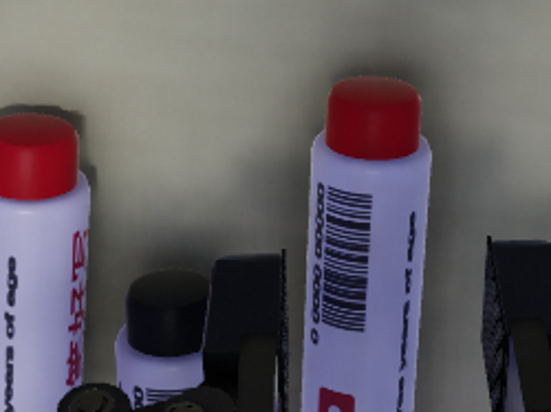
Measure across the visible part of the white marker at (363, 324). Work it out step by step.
Actual size ≈ 1.7 cm
Endpoints: (304, 322), (418, 327)
Size in pixels = √((418 - 304)² + (327 - 322)²) = 114 px
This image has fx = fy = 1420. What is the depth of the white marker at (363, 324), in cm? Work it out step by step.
Depth = focal length · actual size / size in pixels = 1420 · 1.7 / 114 = 21.2 cm
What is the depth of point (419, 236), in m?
0.201
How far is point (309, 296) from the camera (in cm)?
20.5
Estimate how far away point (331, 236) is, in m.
0.198
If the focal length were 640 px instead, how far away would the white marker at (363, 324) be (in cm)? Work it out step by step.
Depth = focal length · actual size / size in pixels = 640 · 1.7 / 114 = 9.5 cm
